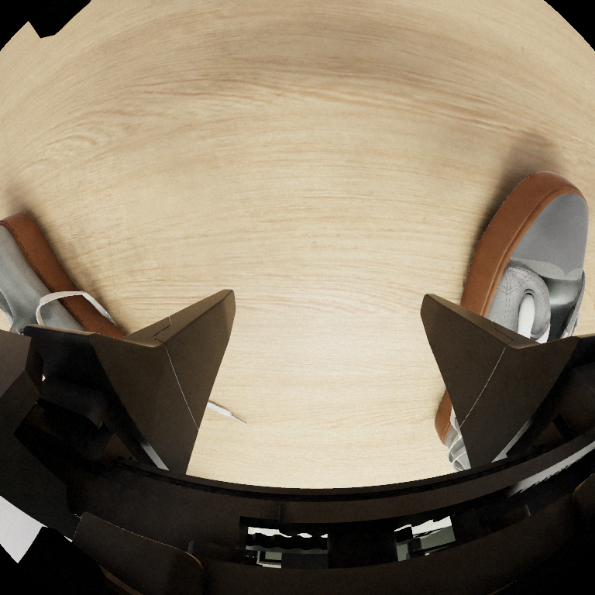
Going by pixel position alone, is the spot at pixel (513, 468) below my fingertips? Yes.
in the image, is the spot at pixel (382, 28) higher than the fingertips Yes.
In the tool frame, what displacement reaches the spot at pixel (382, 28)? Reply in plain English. The gripper should go 1.1 in right, 5.5 in up and 1.8 in forward.
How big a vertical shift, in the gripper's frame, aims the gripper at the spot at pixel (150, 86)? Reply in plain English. You need 4.4 in up.
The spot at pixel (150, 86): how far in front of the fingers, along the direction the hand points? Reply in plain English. Roughly 1.8 in ahead of the tips.
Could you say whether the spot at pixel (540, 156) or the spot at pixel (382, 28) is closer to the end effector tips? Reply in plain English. My pick is the spot at pixel (382, 28).
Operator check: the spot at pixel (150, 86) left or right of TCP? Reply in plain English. I'm going with left.
